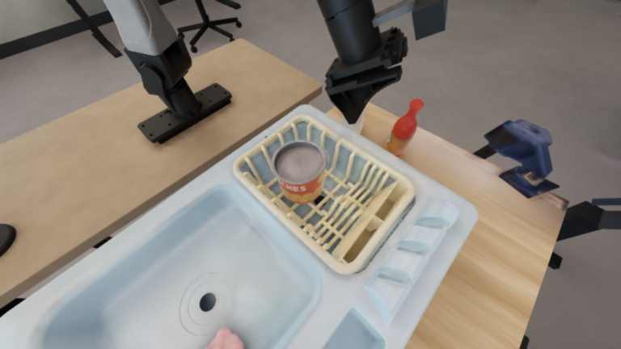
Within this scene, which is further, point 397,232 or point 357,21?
point 357,21

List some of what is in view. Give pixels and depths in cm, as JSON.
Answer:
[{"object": "yellow dish rack", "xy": [354, 245], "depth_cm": 23.6}, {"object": "blue clamp", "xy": [506, 139], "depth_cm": 31.1}]

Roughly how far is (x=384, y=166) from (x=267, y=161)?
15.7cm

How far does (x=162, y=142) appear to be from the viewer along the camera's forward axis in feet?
1.439

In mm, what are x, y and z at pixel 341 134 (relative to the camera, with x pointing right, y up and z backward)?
(43, 55, -284)

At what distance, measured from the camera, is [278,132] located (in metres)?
0.279

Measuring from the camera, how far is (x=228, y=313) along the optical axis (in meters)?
0.225

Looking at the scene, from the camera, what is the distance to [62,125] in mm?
484

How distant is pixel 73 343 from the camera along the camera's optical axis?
193 mm

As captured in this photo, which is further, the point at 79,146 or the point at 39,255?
the point at 79,146

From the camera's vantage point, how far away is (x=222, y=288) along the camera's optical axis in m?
0.240

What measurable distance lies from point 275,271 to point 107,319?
0.604 feet

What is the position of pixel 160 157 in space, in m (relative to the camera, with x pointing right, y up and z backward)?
(-0.303, 0.034, -0.419)

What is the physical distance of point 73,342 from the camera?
7.65 inches

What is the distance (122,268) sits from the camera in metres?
0.217

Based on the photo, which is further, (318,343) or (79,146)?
(79,146)

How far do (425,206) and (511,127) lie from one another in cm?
21.9

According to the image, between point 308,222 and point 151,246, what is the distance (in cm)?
17.9
